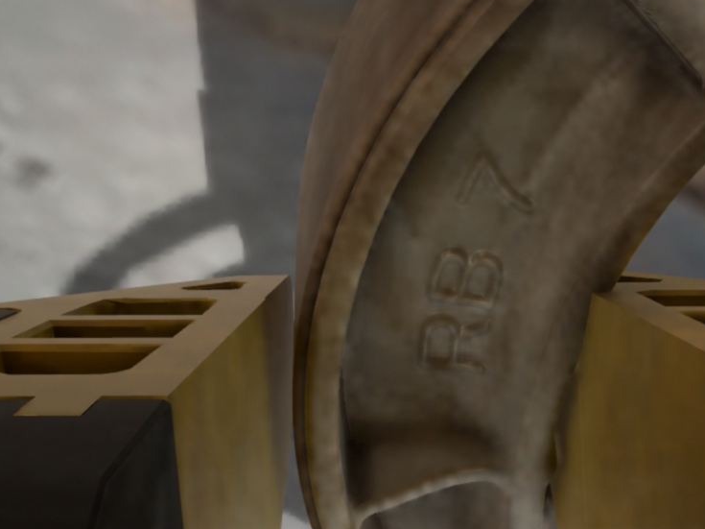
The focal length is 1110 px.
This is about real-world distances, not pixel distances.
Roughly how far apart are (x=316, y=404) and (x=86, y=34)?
0.097 m

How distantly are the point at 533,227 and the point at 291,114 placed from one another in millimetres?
88

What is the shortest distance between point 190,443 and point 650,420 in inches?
1.37

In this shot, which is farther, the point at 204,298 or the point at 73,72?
the point at 73,72

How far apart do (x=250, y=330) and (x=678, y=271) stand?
128 millimetres

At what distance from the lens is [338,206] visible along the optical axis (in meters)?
0.088

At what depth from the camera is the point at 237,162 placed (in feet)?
0.610

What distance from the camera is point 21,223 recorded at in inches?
7.60

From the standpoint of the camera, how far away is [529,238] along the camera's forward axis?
0.328 feet

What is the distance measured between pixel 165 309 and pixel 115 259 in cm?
10.1

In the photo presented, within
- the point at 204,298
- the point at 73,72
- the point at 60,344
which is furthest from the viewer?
the point at 73,72

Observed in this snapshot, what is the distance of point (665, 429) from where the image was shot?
7.8 cm

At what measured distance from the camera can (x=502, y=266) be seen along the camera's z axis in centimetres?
10.2

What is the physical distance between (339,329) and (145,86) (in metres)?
0.096

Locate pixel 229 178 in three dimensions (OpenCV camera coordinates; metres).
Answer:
(-0.021, -0.015, 0.188)

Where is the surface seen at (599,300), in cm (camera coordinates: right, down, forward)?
(2.1, 0.3, 9.5)

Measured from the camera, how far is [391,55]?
0.086m

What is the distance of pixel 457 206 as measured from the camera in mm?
100

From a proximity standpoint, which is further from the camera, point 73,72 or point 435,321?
point 73,72

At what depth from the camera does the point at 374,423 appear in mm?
114

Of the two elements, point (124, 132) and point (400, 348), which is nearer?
point (400, 348)

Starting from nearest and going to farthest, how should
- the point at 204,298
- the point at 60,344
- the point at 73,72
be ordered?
the point at 60,344 < the point at 204,298 < the point at 73,72

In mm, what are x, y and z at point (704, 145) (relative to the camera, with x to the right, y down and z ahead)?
(28, -10, 89)
